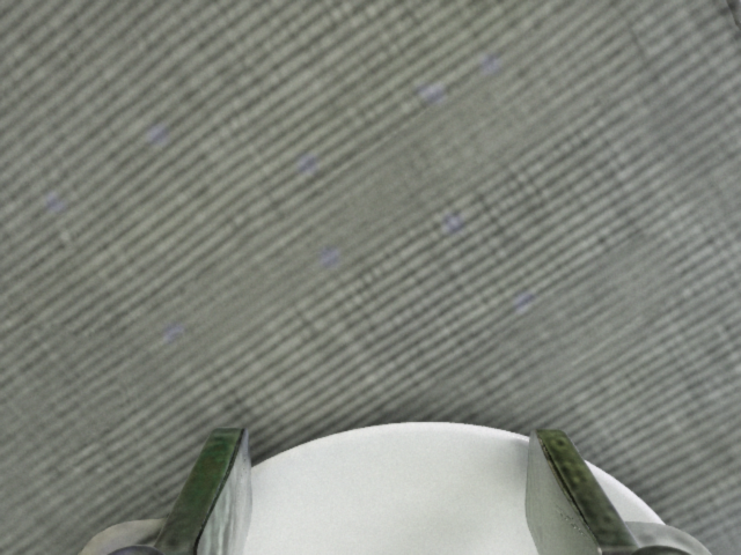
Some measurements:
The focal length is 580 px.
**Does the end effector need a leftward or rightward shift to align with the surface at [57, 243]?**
Left.

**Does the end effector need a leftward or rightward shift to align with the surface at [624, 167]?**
Right.

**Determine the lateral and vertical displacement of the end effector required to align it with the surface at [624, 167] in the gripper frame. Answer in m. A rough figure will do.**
You'd move 0.05 metres right and 0.06 metres up.

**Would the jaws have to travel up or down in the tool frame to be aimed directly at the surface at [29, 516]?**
It's down.

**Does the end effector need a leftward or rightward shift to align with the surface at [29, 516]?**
Left.

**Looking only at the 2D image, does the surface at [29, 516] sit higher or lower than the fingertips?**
The surface at [29, 516] is lower in the 2D image.

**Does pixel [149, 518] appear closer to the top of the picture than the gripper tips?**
No.

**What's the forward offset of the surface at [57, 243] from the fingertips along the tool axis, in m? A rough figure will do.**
About 0.01 metres.

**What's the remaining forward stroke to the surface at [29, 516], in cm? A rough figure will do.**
About 1 centimetre.

